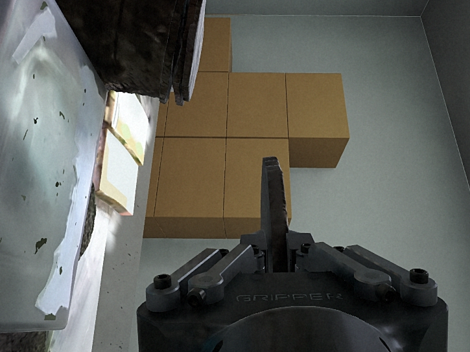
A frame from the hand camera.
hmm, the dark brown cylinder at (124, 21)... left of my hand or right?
left

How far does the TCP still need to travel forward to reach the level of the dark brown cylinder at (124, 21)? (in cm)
27.5 centimetres

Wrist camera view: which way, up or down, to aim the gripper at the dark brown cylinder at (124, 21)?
up

